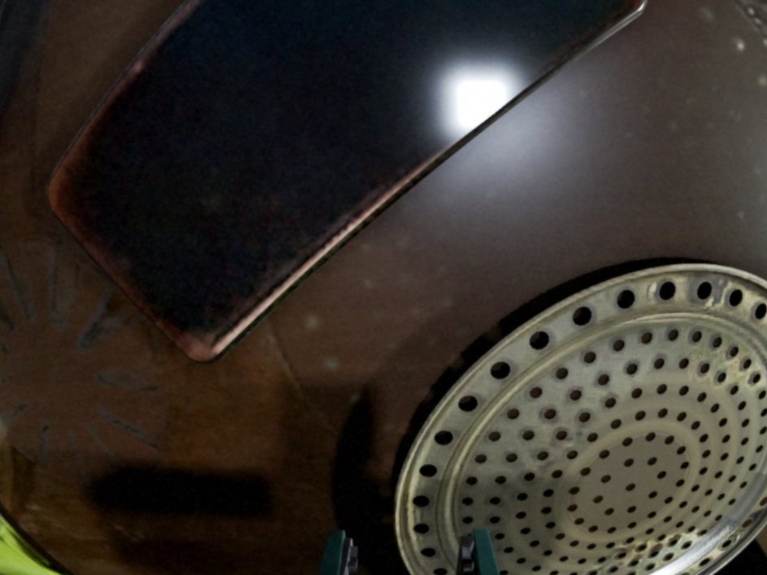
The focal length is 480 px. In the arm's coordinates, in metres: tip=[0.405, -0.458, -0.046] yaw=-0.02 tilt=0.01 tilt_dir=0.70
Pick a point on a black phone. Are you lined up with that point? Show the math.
Black phone: pixel (368, 50)
Going straight down, the gripper lands at: (407, 497)
Gap right in the picture ≈ -0.010 m
Gap up in the picture ≈ 0.128 m
Picture right, in the arm's axes = (cos(yaw), sin(yaw)) = (cos(-0.02), sin(-0.02)) = (1.000, -0.020)
Picture up, in the arm's axes = (-sin(yaw), cos(yaw)) = (0.020, 1.000)
Move = gap right × picture right + gap up × picture up = -0.010 × (1.000, -0.020) + 0.128 × (0.020, 1.000) = (-0.007, 0.128) m
Target = tip + move = (0.405, -0.458) + (-0.007, 0.128) = (0.398, -0.330) m
Length of the move = √((-0.007)² + 0.128²) = 0.128 m
Lined up (within 0.02 m)? 0.128 ≥ 0.02, so no
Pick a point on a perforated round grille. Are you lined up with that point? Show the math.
Perforated round grille: pixel (707, 312)
Going straight down, the gripper lands at: (407, 497)
Gap right in the picture ≈ 0.090 m
Gap up in the picture ≈ 0.064 m
Picture right, in the arm's axes = (cos(yaw), sin(yaw)) = (cos(-0.02), sin(-0.02)) = (1.000, -0.020)
Picture up, in the arm's axes = (-sin(yaw), cos(yaw)) = (0.020, 1.000)
Move = gap right × picture right + gap up × picture up = 0.090 × (1.000, -0.020) + 0.064 × (0.020, 1.000) = (0.091, 0.062) m
Target = tip + move = (0.405, -0.458) + (0.091, 0.062) = (0.496, -0.396) m
Length of the move = √(0.091² + 0.062²) = 0.110 m
Lined up (within 0.02 m)? 0.110 ≥ 0.02, so no
